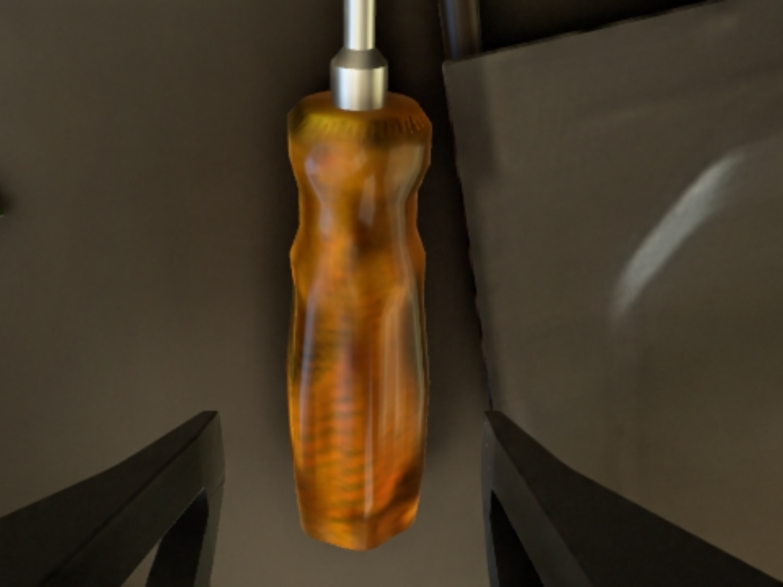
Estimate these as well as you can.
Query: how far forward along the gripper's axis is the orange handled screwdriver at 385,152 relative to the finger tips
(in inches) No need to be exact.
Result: Around 1 inch.
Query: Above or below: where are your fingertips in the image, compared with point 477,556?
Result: In the image, the fingertips are above point 477,556.
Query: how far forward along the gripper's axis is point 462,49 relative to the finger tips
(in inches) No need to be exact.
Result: Around 2 inches.
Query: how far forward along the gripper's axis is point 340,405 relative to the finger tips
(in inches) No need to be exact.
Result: Around 1 inch.
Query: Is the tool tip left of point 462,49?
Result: Yep.
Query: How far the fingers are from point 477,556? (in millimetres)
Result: Around 115 millimetres.
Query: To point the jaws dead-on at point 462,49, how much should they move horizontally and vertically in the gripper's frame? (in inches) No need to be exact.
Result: Move the gripper 1 inch right and 2 inches up.
